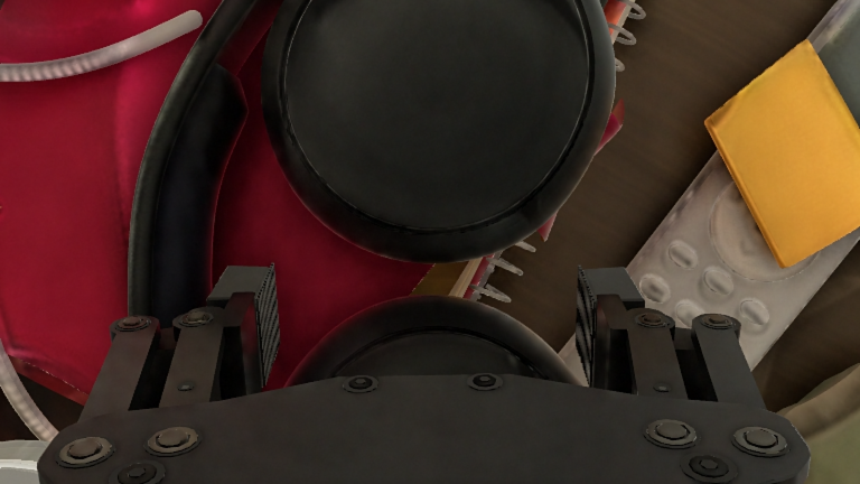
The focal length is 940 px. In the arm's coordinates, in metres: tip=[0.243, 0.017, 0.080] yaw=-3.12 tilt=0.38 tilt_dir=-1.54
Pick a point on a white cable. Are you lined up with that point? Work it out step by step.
White cable: at (65, 65)
Where the gripper would land: (427, 300)
Offset right in the image ~ -0.080 m
Offset up in the image ~ 0.051 m
Image right, in the arm's axes = (cos(yaw), sin(yaw)) = (cos(-3.12), sin(-3.12)) = (-1.000, -0.022)
Image up, in the arm's axes = (-sin(yaw), cos(yaw)) = (0.022, -1.000)
Move = offset right * image right + offset up * image up = -0.080 * (-1.000, -0.022) + 0.051 * (0.022, -1.000) = (0.081, -0.049) m
Goal = tip + move = (0.243, 0.017) + (0.081, -0.049) = (0.324, -0.032) m
Distance to move = sqrt(0.081**2 + (-0.049)**2) = 0.095 m
Lined up (within 0.02 m)? 0.095 >= 0.02, so no
